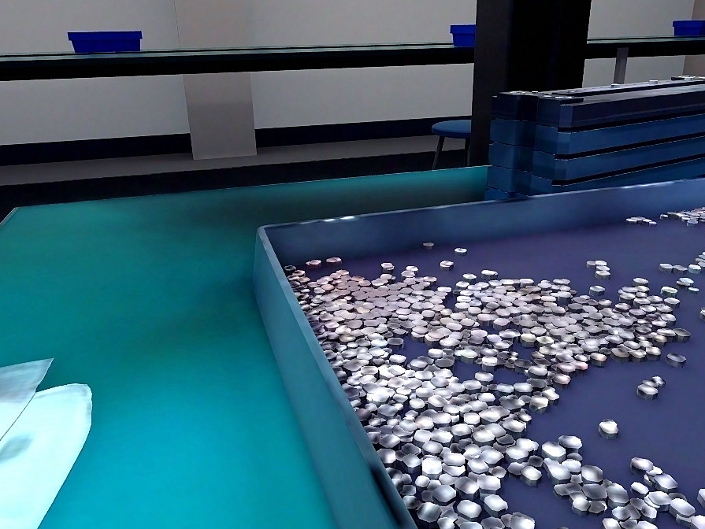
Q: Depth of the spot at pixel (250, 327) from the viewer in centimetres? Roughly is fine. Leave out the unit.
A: 21
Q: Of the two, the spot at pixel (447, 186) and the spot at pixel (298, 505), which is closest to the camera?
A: spot at pixel (298, 505)
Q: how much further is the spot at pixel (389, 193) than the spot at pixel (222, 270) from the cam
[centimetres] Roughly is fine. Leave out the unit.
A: 11
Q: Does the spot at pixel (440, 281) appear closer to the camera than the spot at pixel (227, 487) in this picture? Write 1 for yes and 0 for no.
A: 0
